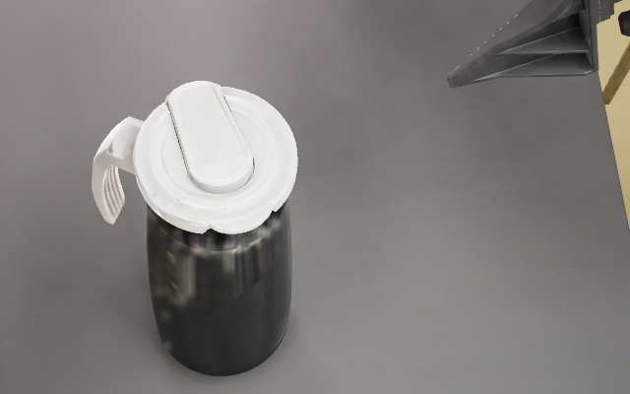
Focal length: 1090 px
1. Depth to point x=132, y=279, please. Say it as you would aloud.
Thirty-one inches.
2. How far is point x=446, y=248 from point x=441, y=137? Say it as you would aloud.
Four inches.
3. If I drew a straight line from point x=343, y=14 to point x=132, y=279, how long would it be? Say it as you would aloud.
Eleven inches.
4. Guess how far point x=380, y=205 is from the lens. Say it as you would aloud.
Thirty-three inches.
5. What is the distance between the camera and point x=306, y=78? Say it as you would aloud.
Thirty-five inches.
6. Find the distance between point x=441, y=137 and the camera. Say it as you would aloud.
Thirty-four inches.
